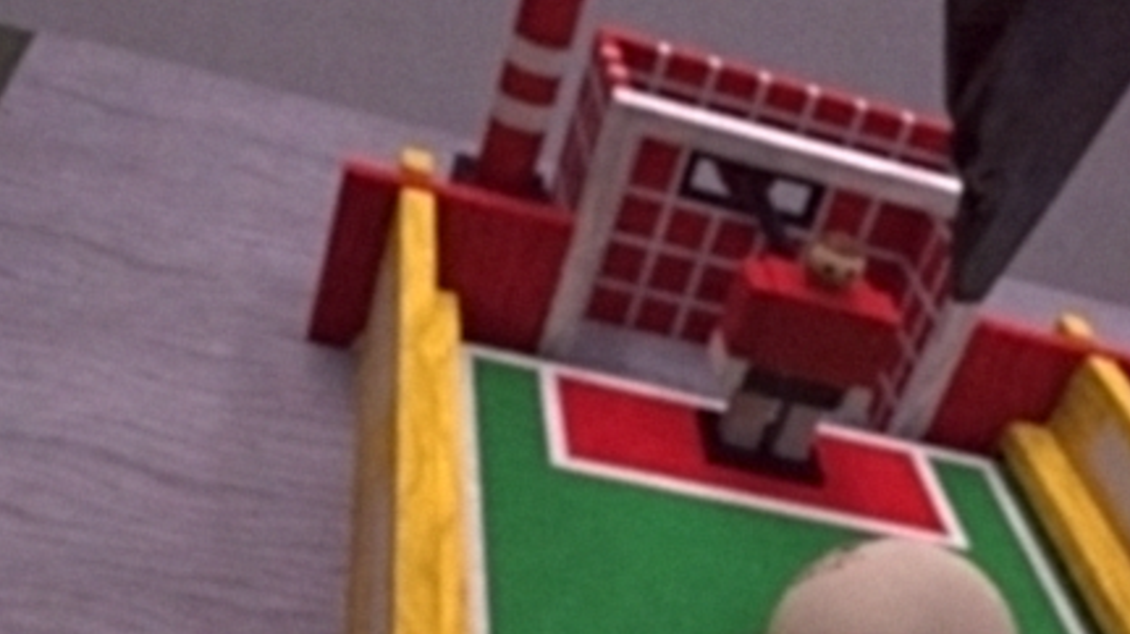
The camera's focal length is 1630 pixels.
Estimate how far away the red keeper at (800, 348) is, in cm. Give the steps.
Physical size ≈ 5.2 cm
Edge pixels: (754, 474), (843, 233)
Size in pixels = √((843 − 754)² + (474 − 233)²) = 257 px
Distance from the camera = focal length × physical size ÷ size in pixels = 1630 × 5.2 ÷ 257 = 33.0 cm
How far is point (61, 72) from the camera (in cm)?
41.7
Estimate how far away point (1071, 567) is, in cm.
33.9
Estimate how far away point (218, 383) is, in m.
0.32
